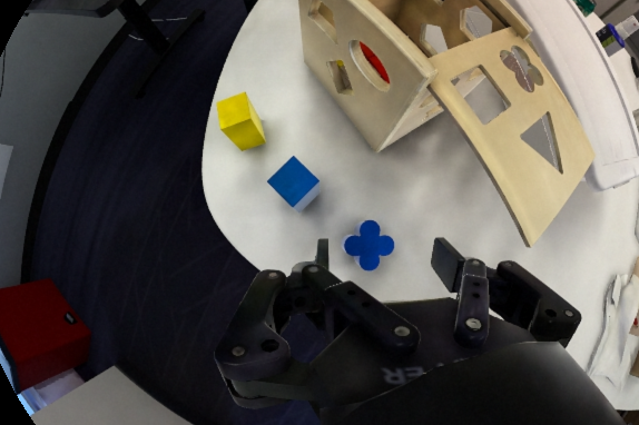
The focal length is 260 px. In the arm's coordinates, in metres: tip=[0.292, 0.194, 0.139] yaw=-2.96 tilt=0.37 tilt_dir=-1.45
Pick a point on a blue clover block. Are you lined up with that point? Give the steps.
Blue clover block: pixel (369, 253)
Going straight down, the gripper lands at: (370, 243)
Offset right in the picture: about 0.000 m
Offset up in the picture: about -0.008 m
Picture right, in the arm's axes = (cos(yaw), sin(yaw)) = (cos(-2.96), sin(-2.96)) = (-0.984, -0.181)
Picture up, in the arm's axes = (-sin(yaw), cos(yaw)) = (0.181, -0.984)
Move = offset right * picture right + offset up * picture up = 0.000 * (-0.984, -0.181) + (-0.008) * (0.181, -0.984) = (-0.001, 0.008) m
New position = tip + move = (0.292, 0.194) + (-0.001, 0.008) = (0.291, 0.202) m
Distance to move = sqrt((-0.001)^2 + 0.008^2) = 0.008 m
Lined up (within 0.02 m)? 0.008 < 0.02, so yes
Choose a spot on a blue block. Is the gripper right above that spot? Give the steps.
Blue block: pixel (295, 189)
Going straight down, the gripper lands at: (370, 243)
Offset right in the picture: about -0.060 m
Offset up in the picture: about 0.042 m
Picture right, in the arm's axes = (cos(yaw), sin(yaw)) = (cos(-2.96), sin(-2.96)) = (-0.984, -0.181)
Picture up, in the arm's axes = (-sin(yaw), cos(yaw)) = (0.181, -0.984)
Move = offset right * picture right + offset up * picture up = -0.060 * (-0.984, -0.181) + 0.042 * (0.181, -0.984) = (0.067, -0.030) m
New position = tip + move = (0.292, 0.194) + (0.067, -0.030) = (0.359, 0.164) m
Distance to move = sqrt(0.067^2 + (-0.030)^2) = 0.073 m
Lined up (within 0.02 m)? 0.073 >= 0.02, so no
